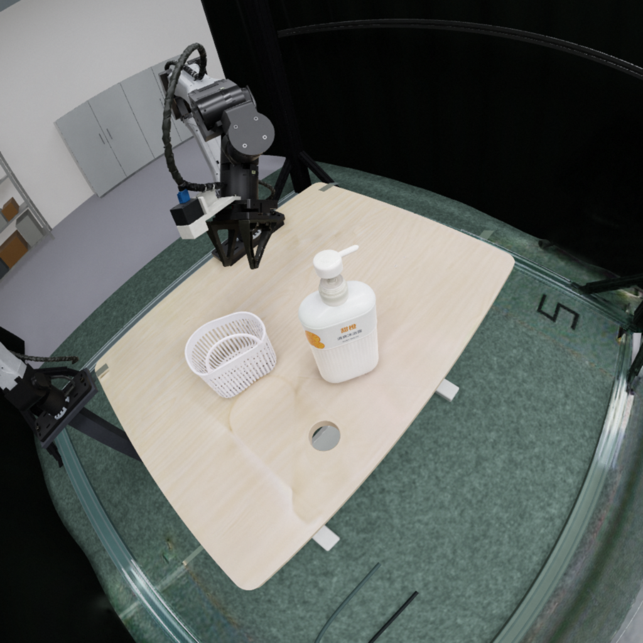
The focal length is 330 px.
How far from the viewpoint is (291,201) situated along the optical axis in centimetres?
88.0

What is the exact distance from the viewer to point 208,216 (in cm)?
39.0

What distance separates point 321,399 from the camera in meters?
0.519

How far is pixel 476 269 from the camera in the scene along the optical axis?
0.623 m

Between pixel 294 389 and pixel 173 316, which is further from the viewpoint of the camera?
pixel 173 316

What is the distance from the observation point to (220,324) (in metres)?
0.543

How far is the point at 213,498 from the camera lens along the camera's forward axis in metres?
0.444

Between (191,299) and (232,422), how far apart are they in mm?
330

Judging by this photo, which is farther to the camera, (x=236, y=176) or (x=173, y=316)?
(x=173, y=316)

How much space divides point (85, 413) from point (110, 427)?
3.98 inches

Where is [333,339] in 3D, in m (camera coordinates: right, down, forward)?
(0.015, 0.023, 0.426)

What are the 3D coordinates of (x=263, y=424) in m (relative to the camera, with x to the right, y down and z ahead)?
(-0.094, 0.166, 0.509)

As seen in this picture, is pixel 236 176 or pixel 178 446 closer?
pixel 236 176

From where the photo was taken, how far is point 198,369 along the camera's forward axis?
527 millimetres

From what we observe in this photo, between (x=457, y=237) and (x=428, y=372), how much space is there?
351mm

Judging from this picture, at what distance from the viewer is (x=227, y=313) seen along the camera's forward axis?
2.190 ft

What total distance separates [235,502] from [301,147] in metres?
1.900

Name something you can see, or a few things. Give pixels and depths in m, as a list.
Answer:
- white pump bottle (346, 344): 0.444 m
- small white basket (218, 372): 0.482 m
